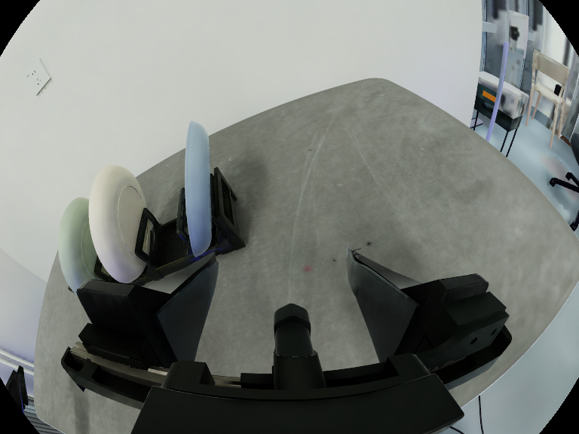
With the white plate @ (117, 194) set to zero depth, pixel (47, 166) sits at 20cm.
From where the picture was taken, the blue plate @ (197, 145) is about 23cm away.
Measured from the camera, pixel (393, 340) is 8cm away.
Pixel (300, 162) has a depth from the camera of 43cm.
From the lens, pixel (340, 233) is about 31cm away.
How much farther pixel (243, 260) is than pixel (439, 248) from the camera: 7cm.
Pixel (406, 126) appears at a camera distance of 42cm.
